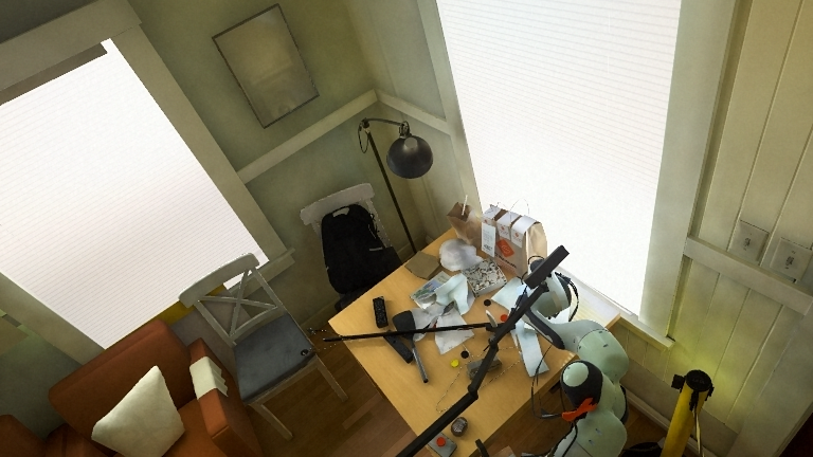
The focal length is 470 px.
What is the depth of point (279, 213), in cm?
261.1
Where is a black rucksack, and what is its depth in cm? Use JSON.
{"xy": [348, 240], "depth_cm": 258.0}
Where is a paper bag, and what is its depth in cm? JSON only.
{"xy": [508, 243], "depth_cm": 200.5}
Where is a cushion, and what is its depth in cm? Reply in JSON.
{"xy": [131, 418], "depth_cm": 212.0}
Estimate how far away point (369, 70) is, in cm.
253.1
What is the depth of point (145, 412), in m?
2.147
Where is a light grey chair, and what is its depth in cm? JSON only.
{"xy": [206, 281], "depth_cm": 243.8}
